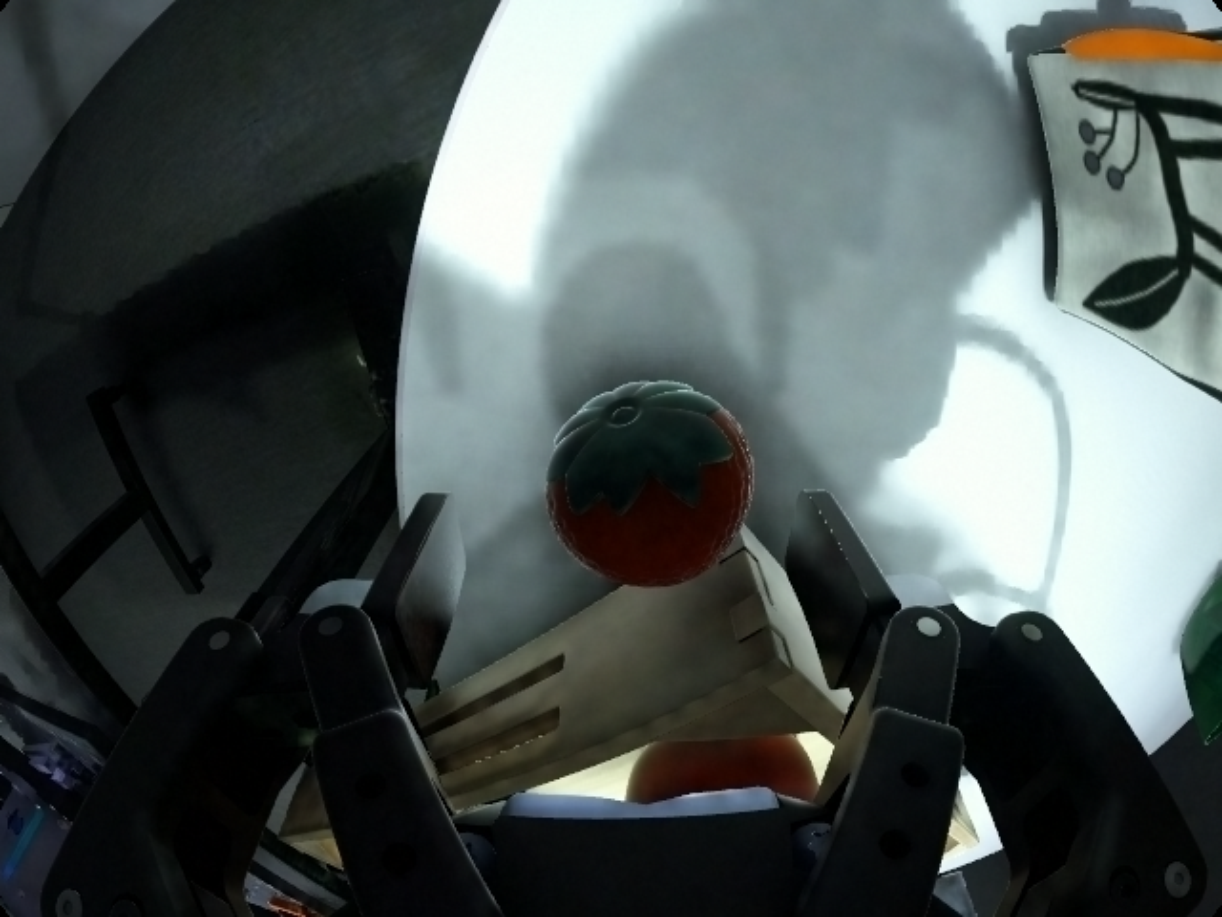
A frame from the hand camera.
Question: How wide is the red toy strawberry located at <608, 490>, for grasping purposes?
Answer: Around 42 millimetres.

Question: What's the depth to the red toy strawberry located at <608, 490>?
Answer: Around 94 millimetres.

